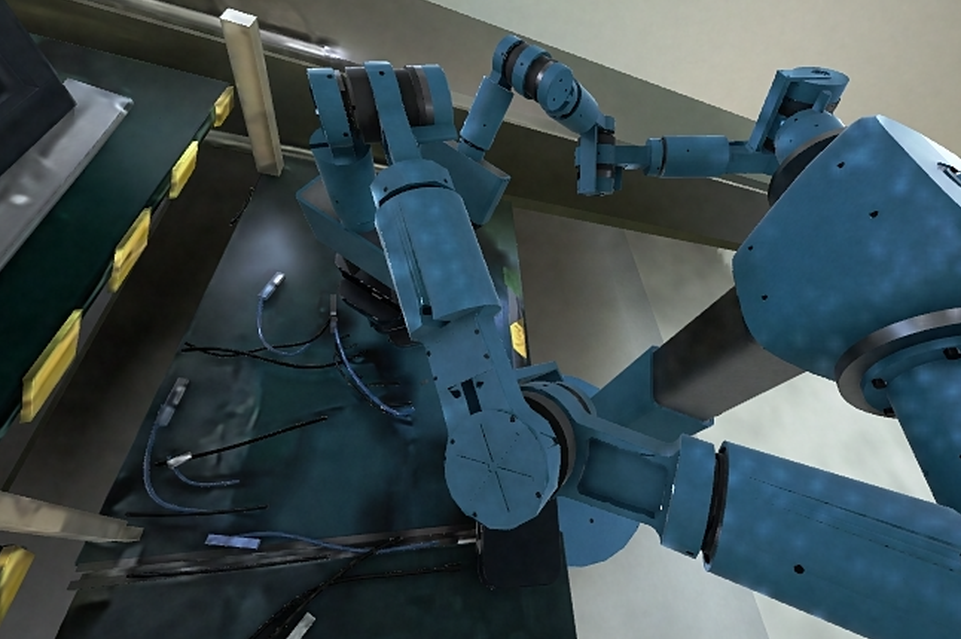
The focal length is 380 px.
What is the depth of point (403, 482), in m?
0.56
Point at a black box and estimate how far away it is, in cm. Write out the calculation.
Position in the image: (359, 302)
Edge pixels: (337, 286), (394, 322)
Span in the image = √((394 - 337)² + (322 - 286)²) = 67 px
Real span ≈ 10.8 cm
Distance = focal length × real span / span in the image = 380 × 10.8 / 67 = 61.3 cm
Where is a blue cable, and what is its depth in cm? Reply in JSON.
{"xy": [247, 541], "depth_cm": 45.5}
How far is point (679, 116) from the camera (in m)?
1.89
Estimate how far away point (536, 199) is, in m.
1.13
